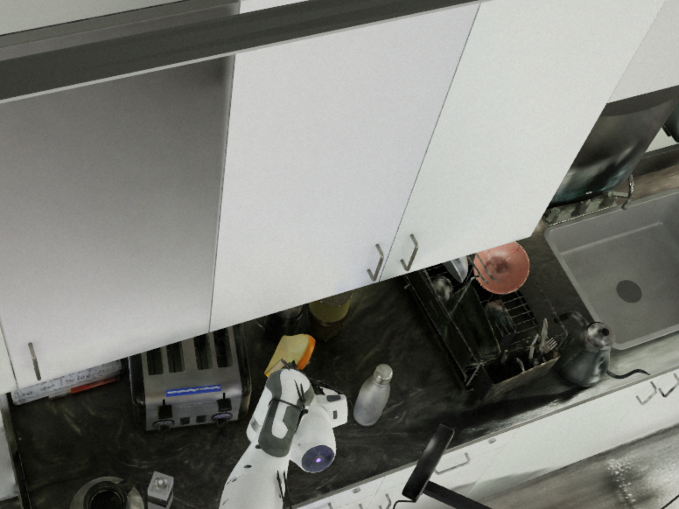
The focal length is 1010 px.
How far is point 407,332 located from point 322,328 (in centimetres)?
26.4

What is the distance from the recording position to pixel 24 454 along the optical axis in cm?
237.6

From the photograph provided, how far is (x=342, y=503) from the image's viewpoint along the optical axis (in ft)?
8.602

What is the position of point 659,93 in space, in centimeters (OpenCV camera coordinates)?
(73.9, -37.3, 233.6)

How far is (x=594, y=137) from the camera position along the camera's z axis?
2335mm

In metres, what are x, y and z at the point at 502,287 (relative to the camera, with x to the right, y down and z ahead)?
(0.431, 0.086, 2.673)

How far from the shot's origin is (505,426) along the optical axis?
2.605m

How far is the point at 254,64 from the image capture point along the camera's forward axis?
1433mm

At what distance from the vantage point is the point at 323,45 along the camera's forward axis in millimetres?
1461

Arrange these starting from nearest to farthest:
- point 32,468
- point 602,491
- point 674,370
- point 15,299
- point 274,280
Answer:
point 15,299 < point 274,280 < point 32,468 < point 674,370 < point 602,491

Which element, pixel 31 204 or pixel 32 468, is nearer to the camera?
pixel 31 204

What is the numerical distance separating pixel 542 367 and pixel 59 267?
135.4cm

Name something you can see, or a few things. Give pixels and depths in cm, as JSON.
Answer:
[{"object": "cupboard", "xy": [570, 34], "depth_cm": 170.2}, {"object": "grey kettle", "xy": [587, 372], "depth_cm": 264.7}]

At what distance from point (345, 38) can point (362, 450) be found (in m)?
1.319

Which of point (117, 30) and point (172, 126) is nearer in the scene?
point (117, 30)

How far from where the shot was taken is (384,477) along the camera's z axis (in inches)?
101.05

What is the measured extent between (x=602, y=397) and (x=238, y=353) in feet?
3.439

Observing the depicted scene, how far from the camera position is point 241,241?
1.846m
